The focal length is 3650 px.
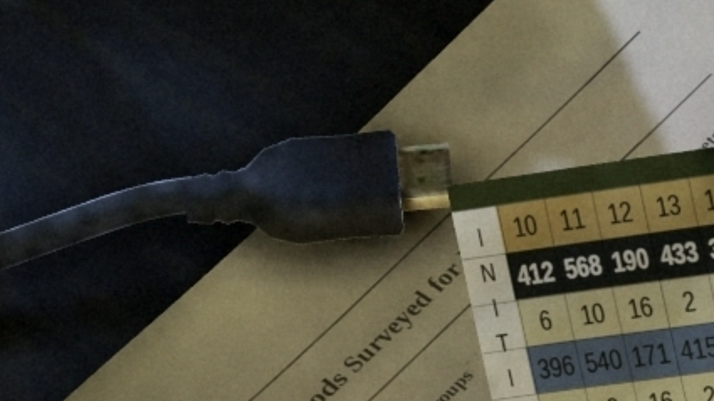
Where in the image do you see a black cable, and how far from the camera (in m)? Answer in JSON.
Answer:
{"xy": [293, 198], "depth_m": 0.620}

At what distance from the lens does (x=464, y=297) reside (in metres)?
0.620

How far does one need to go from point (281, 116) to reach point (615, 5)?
2.49 inches

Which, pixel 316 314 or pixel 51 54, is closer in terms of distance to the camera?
pixel 316 314

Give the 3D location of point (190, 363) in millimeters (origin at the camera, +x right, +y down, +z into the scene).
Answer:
(-28, 28, 620)

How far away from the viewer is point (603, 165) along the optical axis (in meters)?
0.461

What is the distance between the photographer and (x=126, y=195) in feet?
2.065

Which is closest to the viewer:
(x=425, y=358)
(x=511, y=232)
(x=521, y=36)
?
(x=511, y=232)

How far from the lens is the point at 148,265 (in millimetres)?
638

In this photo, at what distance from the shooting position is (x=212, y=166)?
2.131ft

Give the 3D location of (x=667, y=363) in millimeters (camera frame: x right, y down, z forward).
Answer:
(39, 21, 463)

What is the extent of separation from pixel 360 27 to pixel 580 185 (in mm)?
205

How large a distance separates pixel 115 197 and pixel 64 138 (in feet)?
0.109

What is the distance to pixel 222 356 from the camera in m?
0.620

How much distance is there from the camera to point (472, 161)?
0.638 meters

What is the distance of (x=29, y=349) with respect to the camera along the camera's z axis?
2.068 ft

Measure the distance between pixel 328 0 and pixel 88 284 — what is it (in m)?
0.074

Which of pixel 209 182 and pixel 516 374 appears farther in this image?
pixel 209 182
